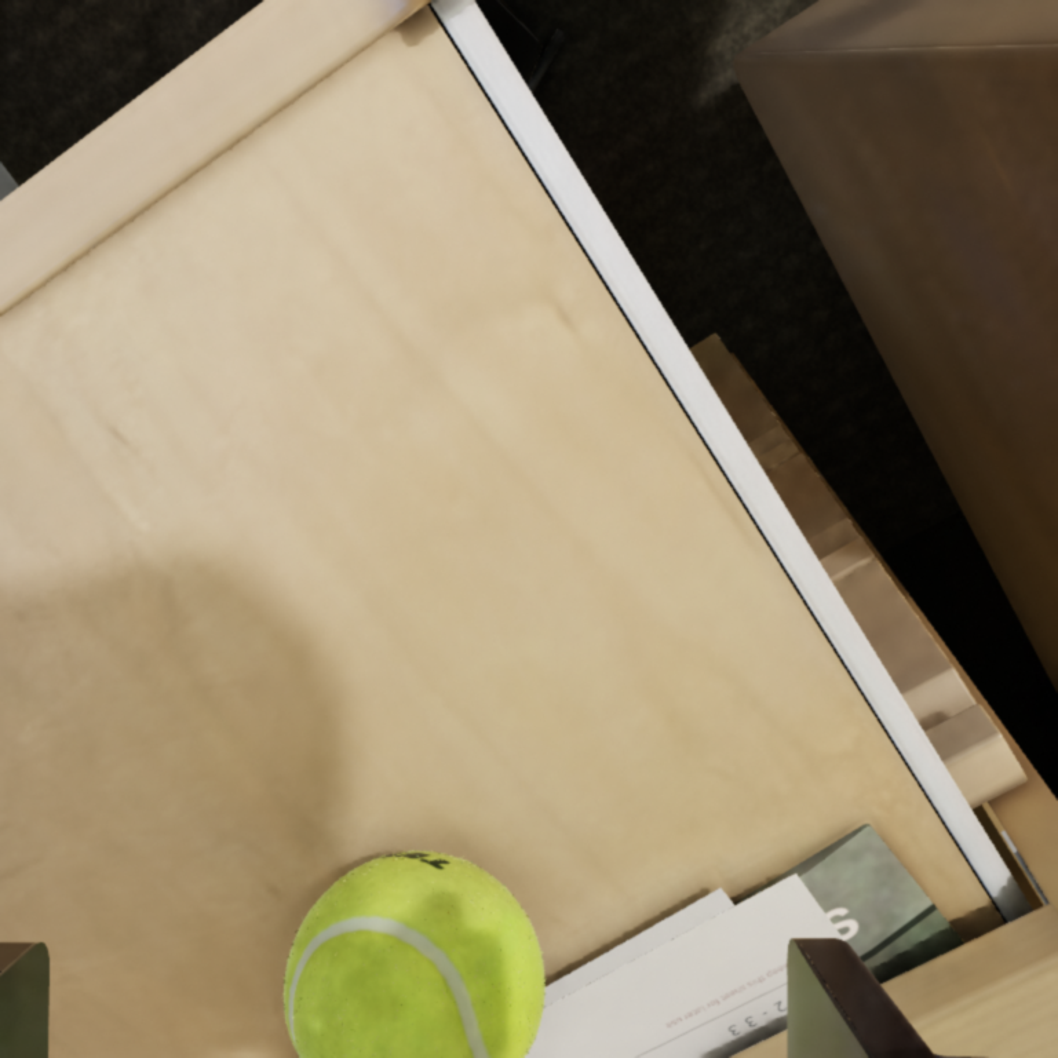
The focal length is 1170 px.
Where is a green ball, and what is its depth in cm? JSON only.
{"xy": [367, 970], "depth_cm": 27.7}
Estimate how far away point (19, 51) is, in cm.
90.4
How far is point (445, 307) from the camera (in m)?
0.274
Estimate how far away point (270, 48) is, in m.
0.251
